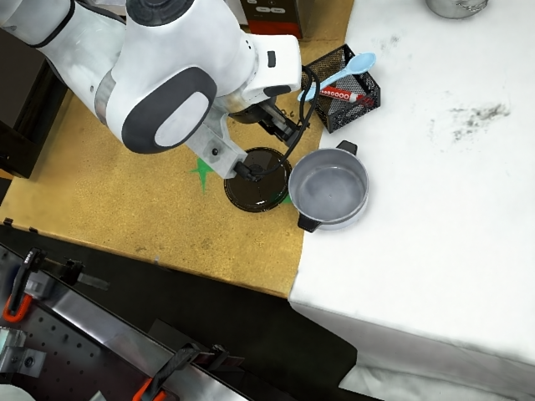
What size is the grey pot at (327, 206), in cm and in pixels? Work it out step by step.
Physical span ≈ 13.3 cm
Opposite edges: (316, 150), (342, 228)
Span in pixels = √((342 - 316)² + (228 - 150)²) = 82 px
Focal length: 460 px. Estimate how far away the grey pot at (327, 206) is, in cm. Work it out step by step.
Depth = focal length × physical span / span in pixels = 460 × 13.3 / 82 = 74.6 cm
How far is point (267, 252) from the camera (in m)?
0.764
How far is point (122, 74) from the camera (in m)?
0.439
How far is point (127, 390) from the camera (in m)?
0.598
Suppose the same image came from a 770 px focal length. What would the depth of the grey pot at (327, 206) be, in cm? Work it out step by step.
Depth = focal length × physical span / span in pixels = 770 × 13.3 / 82 = 124.9 cm
